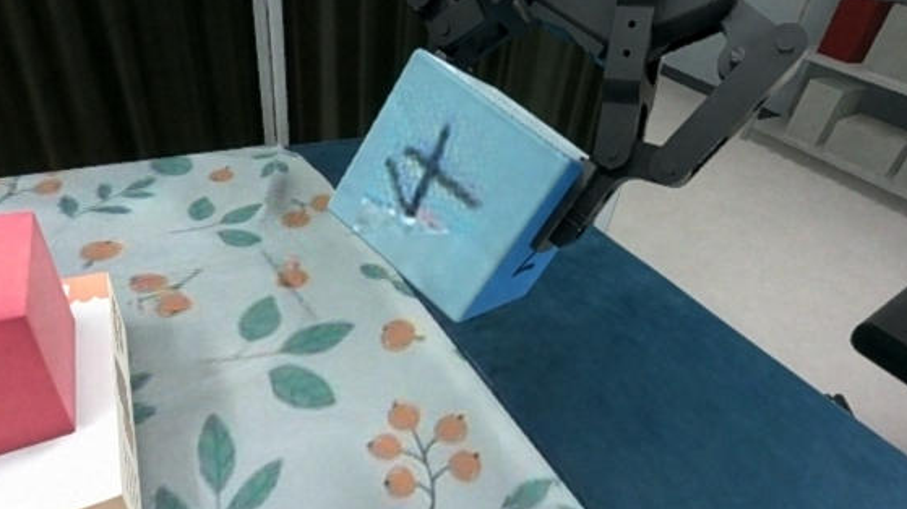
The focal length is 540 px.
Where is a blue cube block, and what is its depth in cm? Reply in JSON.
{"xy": [469, 193], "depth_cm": 18.0}
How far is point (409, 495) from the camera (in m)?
0.275
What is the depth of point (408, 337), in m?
0.358
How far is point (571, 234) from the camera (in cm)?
19.0
